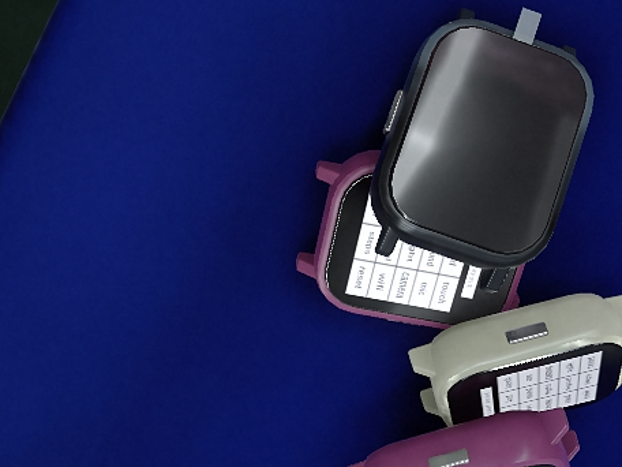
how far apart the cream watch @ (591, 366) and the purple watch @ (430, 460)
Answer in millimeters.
45
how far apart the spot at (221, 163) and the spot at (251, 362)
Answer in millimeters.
57
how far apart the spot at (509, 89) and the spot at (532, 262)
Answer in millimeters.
55
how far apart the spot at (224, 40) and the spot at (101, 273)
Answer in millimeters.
69
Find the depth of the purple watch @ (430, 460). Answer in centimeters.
19.1
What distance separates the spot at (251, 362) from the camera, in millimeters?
217
